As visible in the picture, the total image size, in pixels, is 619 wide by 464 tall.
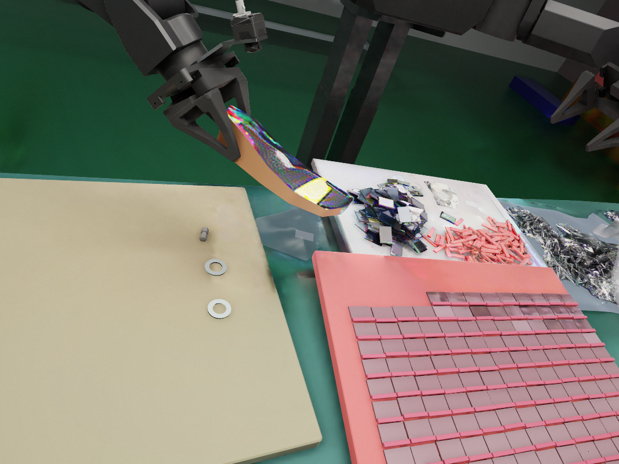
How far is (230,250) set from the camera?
0.55 m

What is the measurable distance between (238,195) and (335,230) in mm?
159

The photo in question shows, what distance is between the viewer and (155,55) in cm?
42.3

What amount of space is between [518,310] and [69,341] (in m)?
0.57

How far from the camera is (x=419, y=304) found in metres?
0.55

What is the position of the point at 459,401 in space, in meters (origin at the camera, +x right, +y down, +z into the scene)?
(0.171, 0.193, 0.467)

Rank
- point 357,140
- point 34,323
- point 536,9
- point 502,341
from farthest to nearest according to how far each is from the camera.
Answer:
point 357,140, point 536,9, point 502,341, point 34,323

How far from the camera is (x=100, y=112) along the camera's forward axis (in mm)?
2087

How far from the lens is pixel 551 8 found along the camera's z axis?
2.584 feet

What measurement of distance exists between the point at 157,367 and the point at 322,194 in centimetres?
24.9

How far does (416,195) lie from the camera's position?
0.79 metres

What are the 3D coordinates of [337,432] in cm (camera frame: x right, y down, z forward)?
(2.9, 20.8, 43.0)

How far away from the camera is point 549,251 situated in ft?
2.63

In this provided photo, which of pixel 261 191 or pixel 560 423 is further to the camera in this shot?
pixel 261 191

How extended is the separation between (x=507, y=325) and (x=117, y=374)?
488 mm

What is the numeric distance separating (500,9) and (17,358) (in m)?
0.94

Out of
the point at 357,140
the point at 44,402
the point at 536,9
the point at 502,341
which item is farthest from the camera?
the point at 357,140

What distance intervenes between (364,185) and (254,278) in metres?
0.33

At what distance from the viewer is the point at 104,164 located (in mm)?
1818

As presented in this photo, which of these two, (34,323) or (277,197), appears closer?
(34,323)

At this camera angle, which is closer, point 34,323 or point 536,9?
point 34,323

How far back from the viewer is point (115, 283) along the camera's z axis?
466 millimetres

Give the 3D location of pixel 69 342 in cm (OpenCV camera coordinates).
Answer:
(-22.9, 10.6, 40.5)
